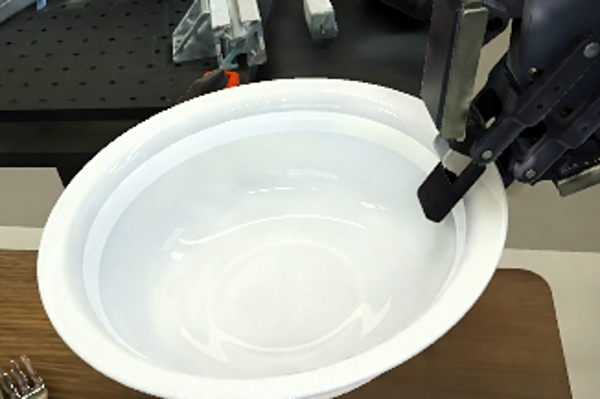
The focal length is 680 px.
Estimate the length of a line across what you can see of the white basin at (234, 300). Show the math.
Actual size ≈ 20.2 cm
Edge pixels: (40, 243), (503, 243)
Apparent size = 503 - 40 = 463 px
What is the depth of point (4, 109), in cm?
54.9
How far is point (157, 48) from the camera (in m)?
0.604
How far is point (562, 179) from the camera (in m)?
0.304
